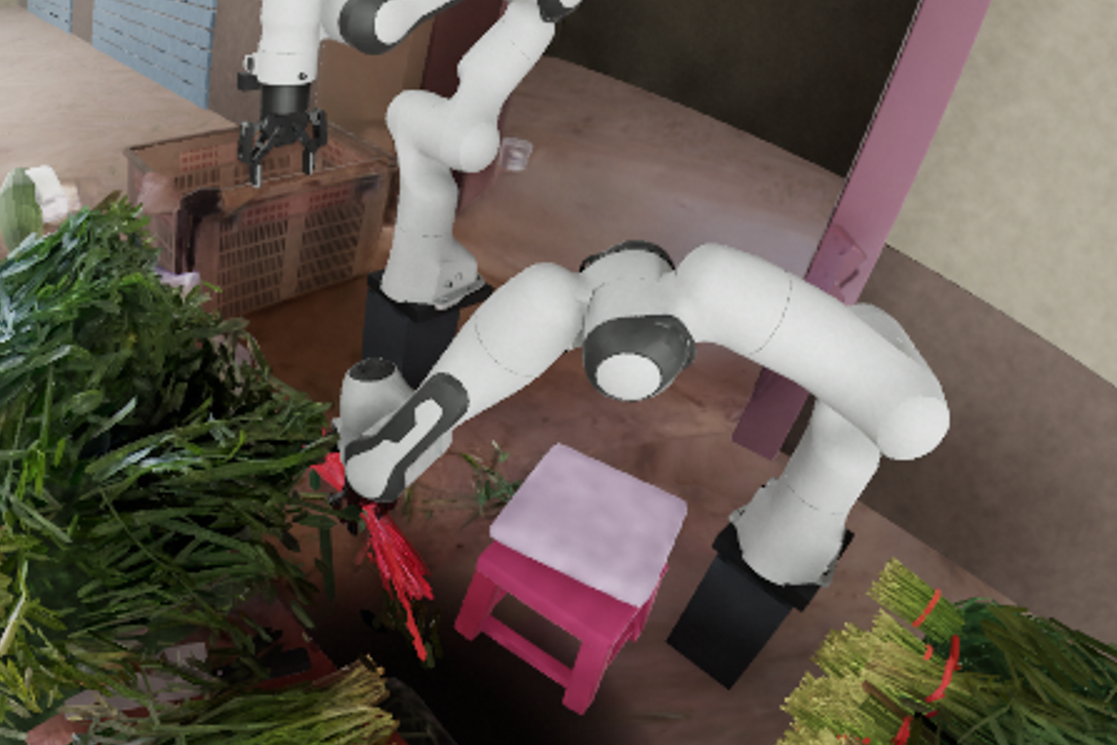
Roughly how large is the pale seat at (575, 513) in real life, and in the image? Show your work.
True span ≈ 24.3 cm
Endpoints: (520, 487), (667, 557)
Span in pixels = √((667 - 520)² + (557 - 487)²) = 163 px
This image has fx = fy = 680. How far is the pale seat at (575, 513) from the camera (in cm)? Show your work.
Distance from the camera = focal length · true span / span in pixels = 680 · 24.3 / 163 = 101.4 cm
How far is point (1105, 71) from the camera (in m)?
0.97
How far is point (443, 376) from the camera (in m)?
0.78
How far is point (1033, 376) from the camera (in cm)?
127.4
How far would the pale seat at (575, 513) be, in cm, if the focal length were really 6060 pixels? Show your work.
Distance from the camera = focal length · true span / span in pixels = 6060 · 24.3 / 163 = 903.4 cm
